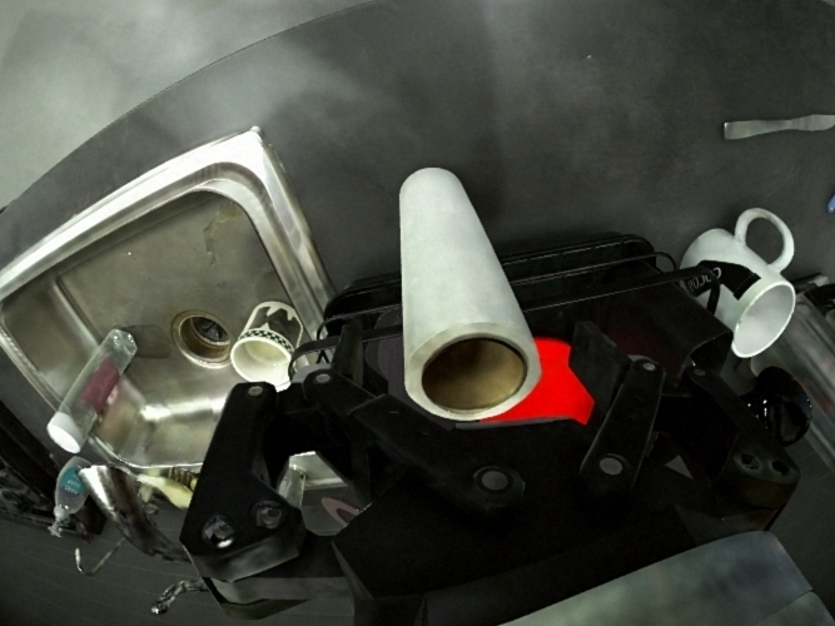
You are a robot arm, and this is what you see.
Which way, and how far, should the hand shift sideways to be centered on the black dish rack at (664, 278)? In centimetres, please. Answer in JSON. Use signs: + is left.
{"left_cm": -14.0}
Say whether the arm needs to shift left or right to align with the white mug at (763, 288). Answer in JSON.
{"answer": "right"}
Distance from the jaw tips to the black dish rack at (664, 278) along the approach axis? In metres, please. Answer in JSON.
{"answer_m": 0.052}
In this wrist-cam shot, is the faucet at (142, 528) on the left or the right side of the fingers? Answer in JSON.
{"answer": "left"}
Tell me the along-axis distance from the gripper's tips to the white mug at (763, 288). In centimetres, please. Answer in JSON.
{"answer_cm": 7.5}
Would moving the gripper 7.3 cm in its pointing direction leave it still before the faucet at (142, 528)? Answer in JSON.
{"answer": false}
